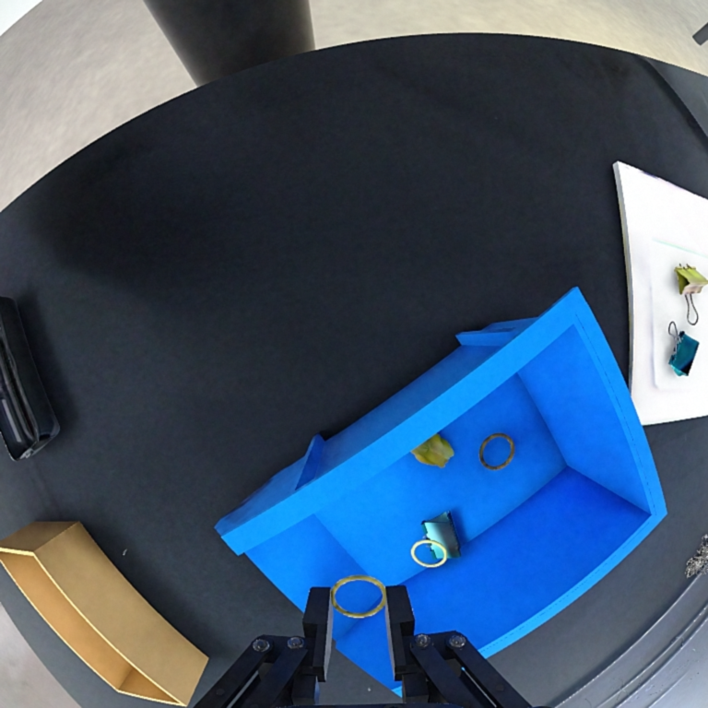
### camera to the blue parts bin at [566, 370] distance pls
Close to 5 inches.

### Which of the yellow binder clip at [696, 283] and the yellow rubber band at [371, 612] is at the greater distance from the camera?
The yellow binder clip is the more distant one.

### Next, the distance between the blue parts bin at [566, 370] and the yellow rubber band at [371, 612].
Looks like 5 inches.

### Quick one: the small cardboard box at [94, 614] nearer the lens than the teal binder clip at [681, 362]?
yes

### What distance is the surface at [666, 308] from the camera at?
The surface at [666, 308] sits about 7 inches away.

